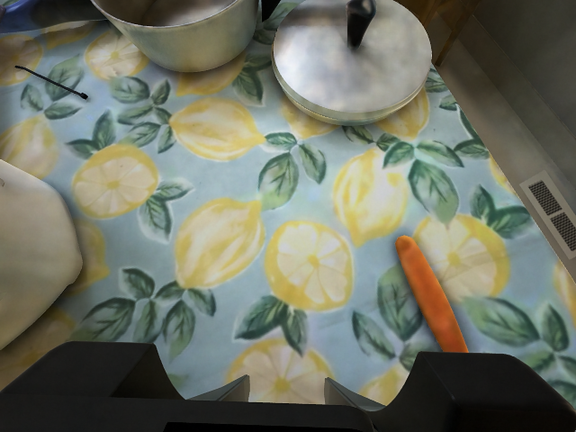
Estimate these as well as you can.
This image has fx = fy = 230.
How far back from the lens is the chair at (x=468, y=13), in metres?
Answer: 0.962 m
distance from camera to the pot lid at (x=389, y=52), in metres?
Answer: 0.219 m
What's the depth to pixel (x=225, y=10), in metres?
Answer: 0.195 m
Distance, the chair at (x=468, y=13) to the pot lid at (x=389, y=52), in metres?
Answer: 1.195 m
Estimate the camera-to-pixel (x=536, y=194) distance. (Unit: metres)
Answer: 0.979 m
